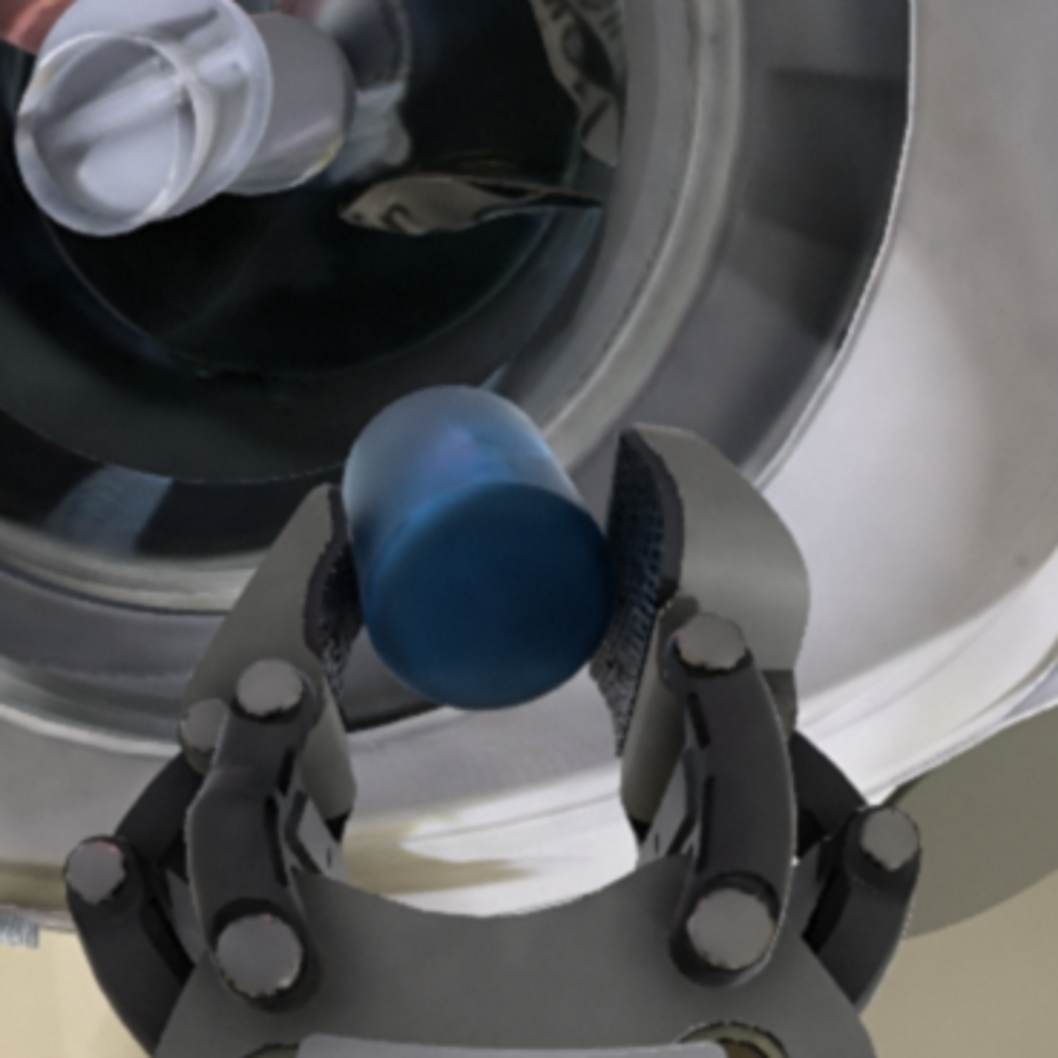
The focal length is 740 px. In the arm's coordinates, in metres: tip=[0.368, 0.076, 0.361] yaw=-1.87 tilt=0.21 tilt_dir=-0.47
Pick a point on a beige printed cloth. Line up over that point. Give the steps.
Beige printed cloth: at (576, 50)
Going straight down, the gripper lands at: (446, 218)
Error right in the picture ≈ 0.063 m
Error up in the picture ≈ 0.085 m
Picture right, in the arm's axes = (cos(yaw), sin(yaw)) = (cos(-1.87), sin(-1.87)) = (-0.295, -0.956)
Picture up, in the arm's axes = (-sin(yaw), cos(yaw)) = (0.956, -0.295)
Move = error right × picture right + error up × picture up = 0.063 × (-0.295, -0.956) + 0.085 × (0.956, -0.295) = (0.063, -0.085) m
Target = tip + move = (0.368, 0.076) + (0.063, -0.085) = (0.431, -0.009) m
Length of the move = √(0.063² + (-0.085)²) = 0.106 m
Lined up before moving (within 0.02 m)? 0.106 ≥ 0.02, so no
